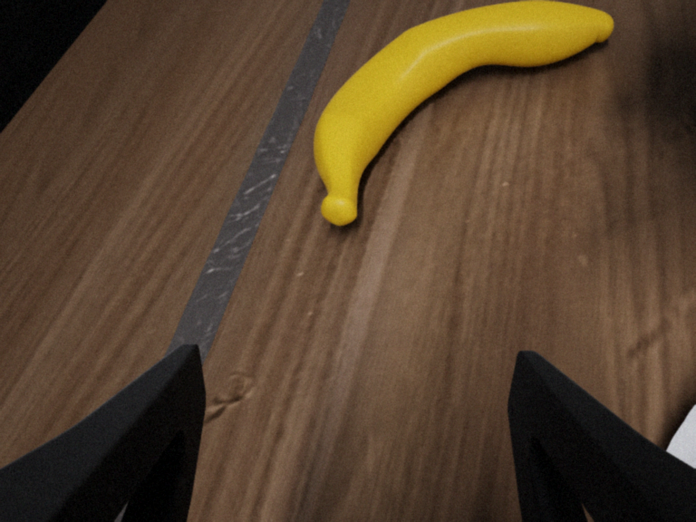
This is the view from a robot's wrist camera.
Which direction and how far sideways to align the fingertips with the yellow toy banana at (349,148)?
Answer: 5 mm to the left
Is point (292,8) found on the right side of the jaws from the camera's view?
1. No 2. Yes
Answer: 1
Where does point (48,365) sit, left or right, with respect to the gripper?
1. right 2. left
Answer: 2
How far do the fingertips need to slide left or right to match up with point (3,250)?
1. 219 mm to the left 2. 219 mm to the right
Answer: 1
